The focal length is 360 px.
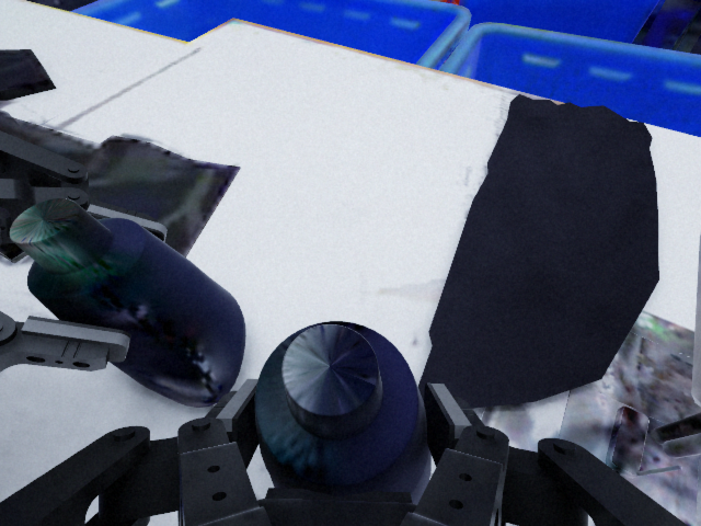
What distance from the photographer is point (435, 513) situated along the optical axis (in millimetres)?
63

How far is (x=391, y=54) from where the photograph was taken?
1129 millimetres

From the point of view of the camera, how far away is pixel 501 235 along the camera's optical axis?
0.31 metres

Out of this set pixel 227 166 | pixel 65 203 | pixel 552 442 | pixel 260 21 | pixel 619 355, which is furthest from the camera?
pixel 260 21

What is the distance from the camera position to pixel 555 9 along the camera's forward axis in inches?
53.25

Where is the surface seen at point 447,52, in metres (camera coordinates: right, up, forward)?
(0.232, 0.508, 0.876)

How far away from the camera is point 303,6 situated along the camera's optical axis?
1.16m

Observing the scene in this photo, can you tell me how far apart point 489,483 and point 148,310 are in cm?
15.4

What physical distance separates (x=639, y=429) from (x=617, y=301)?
92 millimetres

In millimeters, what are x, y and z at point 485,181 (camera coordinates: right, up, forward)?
(130, 79, 353)

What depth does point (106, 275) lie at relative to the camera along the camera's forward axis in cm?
14.5

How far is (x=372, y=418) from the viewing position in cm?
10.8

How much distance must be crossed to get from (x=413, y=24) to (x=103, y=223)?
45.29 inches

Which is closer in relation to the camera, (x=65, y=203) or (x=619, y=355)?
(x=65, y=203)

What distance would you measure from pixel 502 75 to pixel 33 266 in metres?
1.11

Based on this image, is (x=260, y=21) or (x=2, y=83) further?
(x=260, y=21)

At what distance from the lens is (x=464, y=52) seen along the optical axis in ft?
2.73

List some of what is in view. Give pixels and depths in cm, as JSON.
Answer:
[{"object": "thread cone", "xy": [156, 283], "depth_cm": 16.1}]
